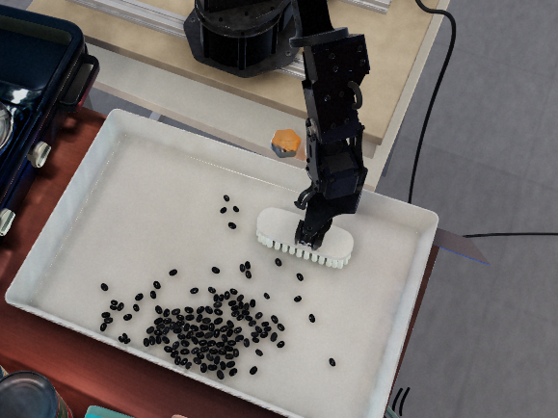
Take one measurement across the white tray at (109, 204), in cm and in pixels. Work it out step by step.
True size ≈ 38.8 cm
Edges: (51, 213), (407, 330)
Apparent size = √((407 - 51)² + (330 - 213)²) = 375 px
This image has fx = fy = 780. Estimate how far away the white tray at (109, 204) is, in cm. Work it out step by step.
Distance = focal length × true size / apparent size = 780 × 38.8 / 375 = 80.7 cm
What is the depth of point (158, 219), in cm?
85.1
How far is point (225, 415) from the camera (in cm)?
74.0
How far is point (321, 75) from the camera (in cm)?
63.5
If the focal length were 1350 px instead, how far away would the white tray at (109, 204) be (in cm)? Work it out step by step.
Distance = focal length × true size / apparent size = 1350 × 38.8 / 375 = 139.7 cm
